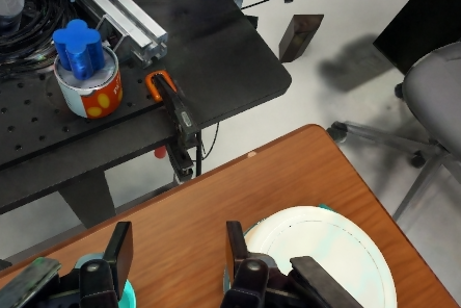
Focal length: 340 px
From the fingertips, the distance to pixel [145, 293] comes to 12.6cm.
From the fingertips, the distance to the blue lobed block at [79, 48] comes to 21.4cm.
From the fingertips, the distance to pixel [430, 298] comes to 27.3cm.
